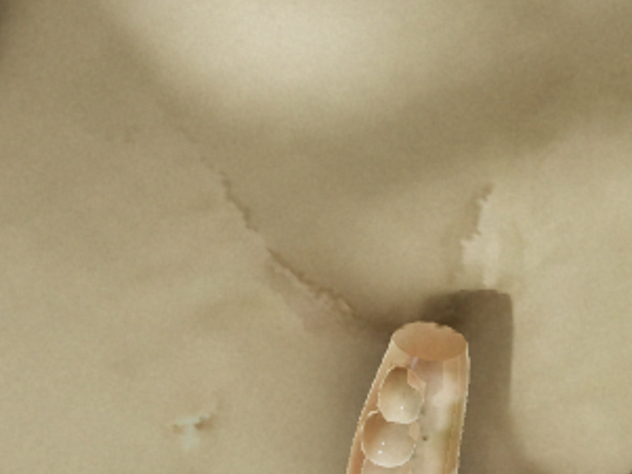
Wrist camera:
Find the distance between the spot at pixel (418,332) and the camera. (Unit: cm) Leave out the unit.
16.2
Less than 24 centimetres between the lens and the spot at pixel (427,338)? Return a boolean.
true
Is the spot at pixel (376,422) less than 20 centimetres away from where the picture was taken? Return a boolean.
true
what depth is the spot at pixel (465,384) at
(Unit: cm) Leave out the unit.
16.2
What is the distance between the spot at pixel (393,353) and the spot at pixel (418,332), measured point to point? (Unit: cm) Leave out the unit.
0.4
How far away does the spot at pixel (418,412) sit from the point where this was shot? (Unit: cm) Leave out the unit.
15.8
